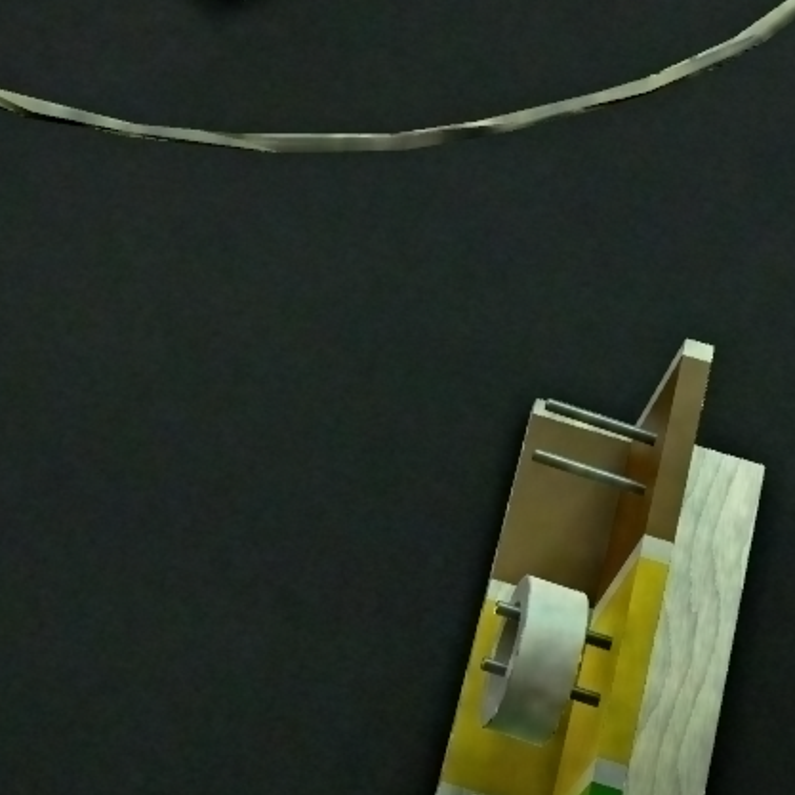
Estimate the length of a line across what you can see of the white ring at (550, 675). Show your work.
Actual span ~ 3.9 cm
Edges: (510, 735), (560, 585)
Span in pixels = sqrt((560 - 510)**2 + (735 - 585)**2) = 158 px
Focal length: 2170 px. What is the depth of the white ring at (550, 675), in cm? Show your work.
Depth = focal length * actual span / span in pixels = 2170 * 3.9 / 158 = 53.6 cm
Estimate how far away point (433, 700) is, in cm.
60.1
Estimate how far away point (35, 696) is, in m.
0.59
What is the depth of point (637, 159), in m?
0.69
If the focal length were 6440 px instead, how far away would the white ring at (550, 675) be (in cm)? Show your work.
Depth = focal length * actual span / span in pixels = 6440 * 3.9 / 158 = 159.0 cm
